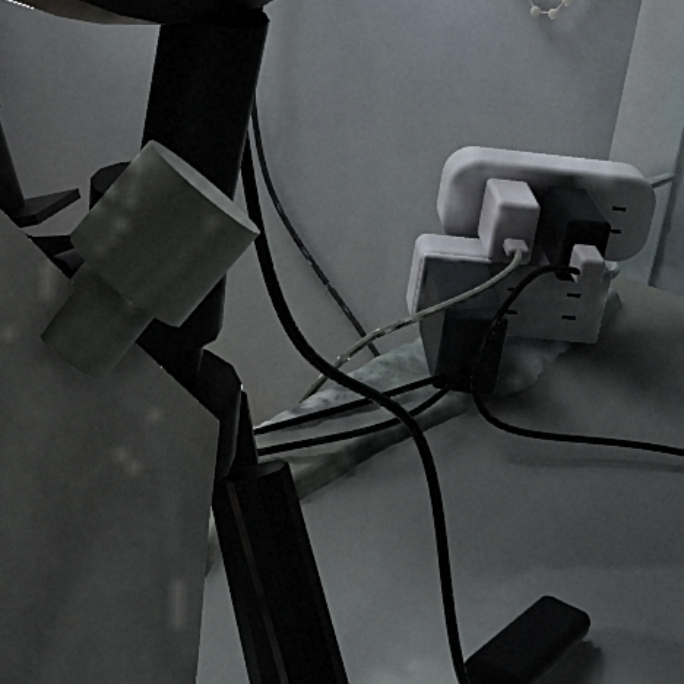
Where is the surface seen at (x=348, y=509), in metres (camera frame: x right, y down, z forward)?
(0.003, 0.066, 0.503)

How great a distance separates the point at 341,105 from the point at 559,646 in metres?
0.526

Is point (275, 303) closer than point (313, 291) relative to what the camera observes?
Yes

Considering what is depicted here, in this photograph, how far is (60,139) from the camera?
3.389ft

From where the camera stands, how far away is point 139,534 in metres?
0.186

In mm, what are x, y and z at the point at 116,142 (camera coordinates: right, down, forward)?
(-180, -159, 998)

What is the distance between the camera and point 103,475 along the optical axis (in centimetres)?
17.7

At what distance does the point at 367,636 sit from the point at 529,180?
0.961ft

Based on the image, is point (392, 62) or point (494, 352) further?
point (392, 62)

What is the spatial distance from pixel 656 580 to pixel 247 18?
30.9 centimetres

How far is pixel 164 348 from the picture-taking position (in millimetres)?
283

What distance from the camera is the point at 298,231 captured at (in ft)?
3.021

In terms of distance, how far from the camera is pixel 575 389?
619mm

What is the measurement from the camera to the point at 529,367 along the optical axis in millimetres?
627

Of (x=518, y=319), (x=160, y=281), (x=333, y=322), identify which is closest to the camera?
(x=160, y=281)

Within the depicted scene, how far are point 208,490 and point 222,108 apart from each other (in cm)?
9.8

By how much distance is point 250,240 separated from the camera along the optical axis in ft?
0.541

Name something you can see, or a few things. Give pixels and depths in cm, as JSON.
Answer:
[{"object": "white charger", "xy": [502, 203], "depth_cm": 61.1}, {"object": "small black charger", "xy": [570, 217], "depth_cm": 60.4}]
